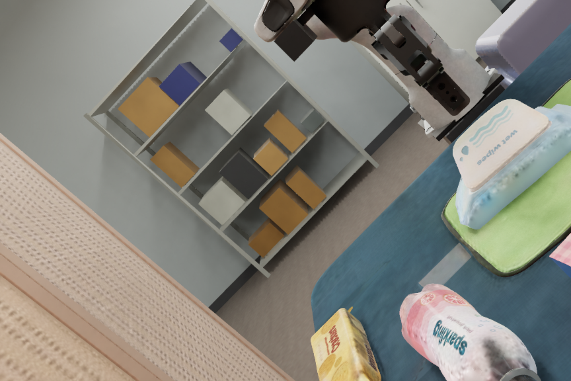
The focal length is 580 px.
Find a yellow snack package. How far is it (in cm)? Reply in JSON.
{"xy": [348, 361], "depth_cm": 63.2}
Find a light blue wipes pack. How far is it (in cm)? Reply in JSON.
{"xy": [493, 151], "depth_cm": 71.7}
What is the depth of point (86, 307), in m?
0.975
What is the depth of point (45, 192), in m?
1.258
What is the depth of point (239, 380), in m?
1.234
